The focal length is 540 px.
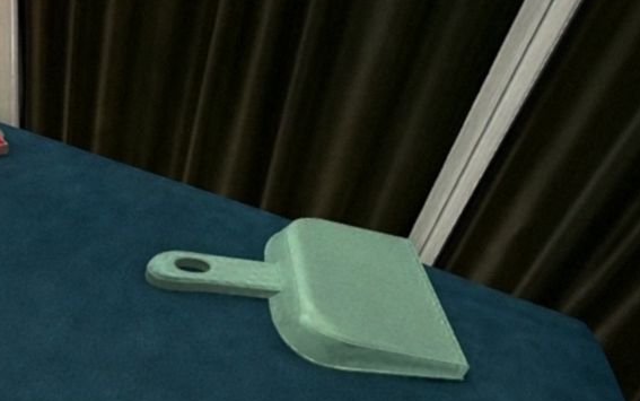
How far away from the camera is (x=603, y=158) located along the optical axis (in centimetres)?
48.1

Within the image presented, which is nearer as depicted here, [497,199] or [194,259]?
[194,259]

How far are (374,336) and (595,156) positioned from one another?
11.38 inches

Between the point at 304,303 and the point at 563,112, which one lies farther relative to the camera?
the point at 563,112

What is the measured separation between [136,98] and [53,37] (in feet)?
0.303

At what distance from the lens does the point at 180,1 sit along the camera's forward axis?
50.6 centimetres

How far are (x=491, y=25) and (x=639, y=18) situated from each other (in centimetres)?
11.8

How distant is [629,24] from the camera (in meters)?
0.454

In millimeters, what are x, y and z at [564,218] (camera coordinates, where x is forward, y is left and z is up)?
(512, -233, -18)

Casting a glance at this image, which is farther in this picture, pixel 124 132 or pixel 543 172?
pixel 124 132

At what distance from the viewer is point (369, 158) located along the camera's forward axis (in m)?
0.581

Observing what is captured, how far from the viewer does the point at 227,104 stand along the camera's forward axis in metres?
0.558

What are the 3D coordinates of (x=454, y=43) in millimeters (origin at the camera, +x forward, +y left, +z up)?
(515, -127, 147)

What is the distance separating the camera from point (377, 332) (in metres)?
0.338

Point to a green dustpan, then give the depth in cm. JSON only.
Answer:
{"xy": [332, 314], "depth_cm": 33.6}

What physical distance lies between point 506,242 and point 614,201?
0.115 meters

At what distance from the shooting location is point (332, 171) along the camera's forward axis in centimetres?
59.0

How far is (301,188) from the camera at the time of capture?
60.3 cm
